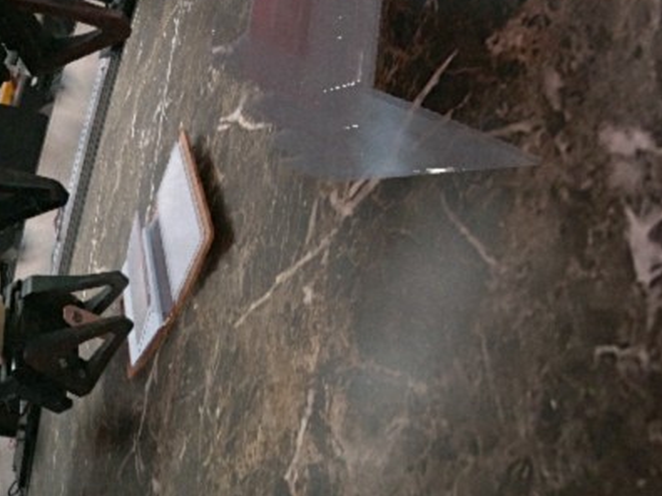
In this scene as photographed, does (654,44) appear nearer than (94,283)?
Yes

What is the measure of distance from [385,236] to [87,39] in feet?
0.585

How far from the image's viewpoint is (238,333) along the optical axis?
0.901ft

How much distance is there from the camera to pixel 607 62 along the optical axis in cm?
13.9

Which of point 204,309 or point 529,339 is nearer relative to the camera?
point 529,339

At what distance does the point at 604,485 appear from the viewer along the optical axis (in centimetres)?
12.1

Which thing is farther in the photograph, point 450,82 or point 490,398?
point 450,82

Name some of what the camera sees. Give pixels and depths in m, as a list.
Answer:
- clear plastic rack (328,30): 0.111 m
- card holder (178,224): 0.334 m

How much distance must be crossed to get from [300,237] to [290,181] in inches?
1.24

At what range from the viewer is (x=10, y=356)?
1.174 feet

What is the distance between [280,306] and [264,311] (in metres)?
0.013

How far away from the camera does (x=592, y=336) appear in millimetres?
134

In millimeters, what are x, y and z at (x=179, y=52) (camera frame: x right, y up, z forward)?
(-124, 165, 431)

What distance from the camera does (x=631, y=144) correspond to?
5.18 inches

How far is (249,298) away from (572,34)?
0.189 meters

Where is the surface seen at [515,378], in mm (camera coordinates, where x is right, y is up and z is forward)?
(53, -37, 150)

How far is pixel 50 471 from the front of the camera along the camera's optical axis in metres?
0.539

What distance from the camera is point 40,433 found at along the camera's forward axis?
23.92 inches
